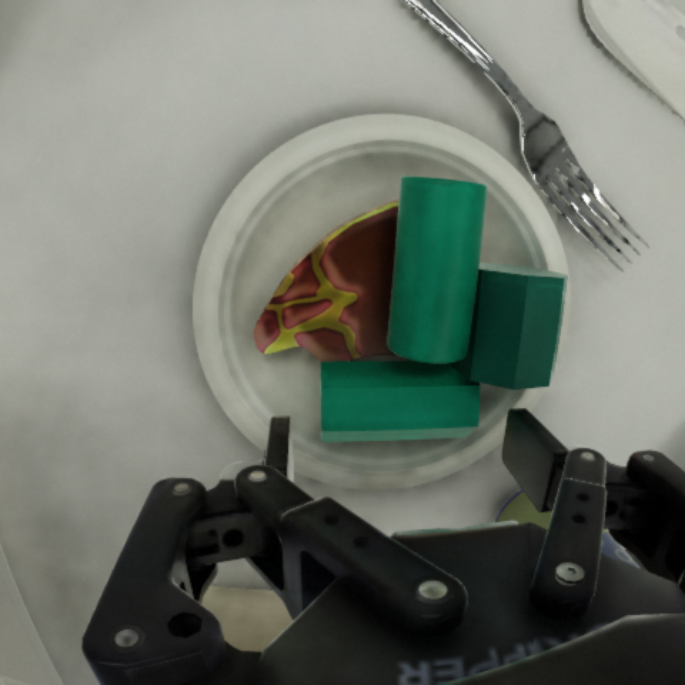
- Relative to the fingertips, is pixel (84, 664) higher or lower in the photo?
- lower
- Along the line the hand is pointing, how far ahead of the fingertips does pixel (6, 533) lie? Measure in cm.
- 3.5 cm
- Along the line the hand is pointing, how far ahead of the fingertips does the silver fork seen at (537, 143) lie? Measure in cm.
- 2.8 cm
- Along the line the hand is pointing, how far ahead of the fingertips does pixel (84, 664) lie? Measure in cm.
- 3.5 cm
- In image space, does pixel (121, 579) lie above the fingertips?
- no
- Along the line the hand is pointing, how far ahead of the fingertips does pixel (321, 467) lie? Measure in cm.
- 1.7 cm
